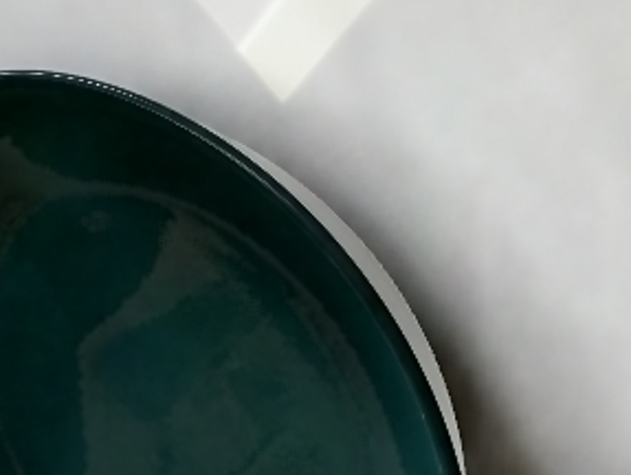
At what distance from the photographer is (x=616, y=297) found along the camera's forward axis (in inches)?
3.91

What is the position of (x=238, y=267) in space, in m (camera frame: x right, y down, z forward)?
(-0.012, 0.005, 0.123)

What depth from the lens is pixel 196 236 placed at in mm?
126

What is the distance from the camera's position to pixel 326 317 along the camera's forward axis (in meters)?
0.117

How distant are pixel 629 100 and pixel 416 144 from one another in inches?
1.19

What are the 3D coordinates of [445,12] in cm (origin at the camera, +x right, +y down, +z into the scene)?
(1.8, -3.1, 10.2)

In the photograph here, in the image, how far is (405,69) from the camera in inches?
4.20

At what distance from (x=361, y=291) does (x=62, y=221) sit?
0.227 ft

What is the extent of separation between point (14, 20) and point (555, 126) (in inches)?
3.83

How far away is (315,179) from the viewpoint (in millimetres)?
119

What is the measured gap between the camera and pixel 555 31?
9.5 centimetres

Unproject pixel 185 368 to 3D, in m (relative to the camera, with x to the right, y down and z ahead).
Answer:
(-0.022, 0.023, 0.135)

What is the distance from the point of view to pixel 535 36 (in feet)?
0.316

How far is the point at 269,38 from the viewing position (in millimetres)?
117

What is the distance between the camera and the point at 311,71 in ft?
0.376
